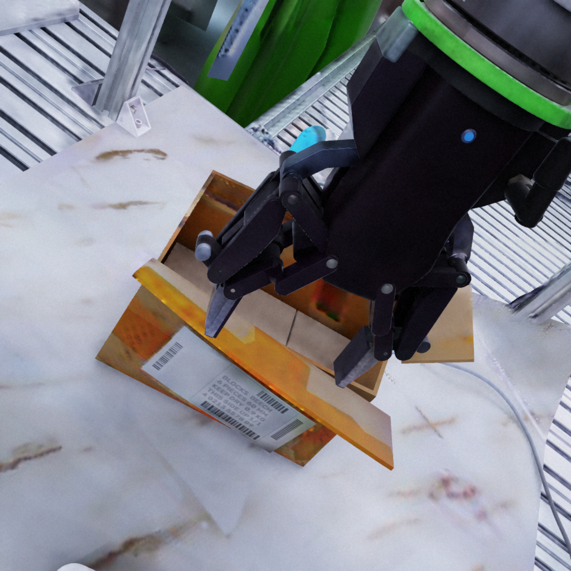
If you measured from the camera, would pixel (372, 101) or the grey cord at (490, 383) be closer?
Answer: pixel (372, 101)
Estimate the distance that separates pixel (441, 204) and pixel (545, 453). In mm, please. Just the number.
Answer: 534
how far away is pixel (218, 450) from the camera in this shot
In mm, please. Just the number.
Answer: 519
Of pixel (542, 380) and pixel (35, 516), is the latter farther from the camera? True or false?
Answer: false
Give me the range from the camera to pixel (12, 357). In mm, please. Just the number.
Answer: 483
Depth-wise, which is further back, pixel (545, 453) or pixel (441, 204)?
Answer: pixel (545, 453)
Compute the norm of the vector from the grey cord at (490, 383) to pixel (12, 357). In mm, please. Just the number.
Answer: 504
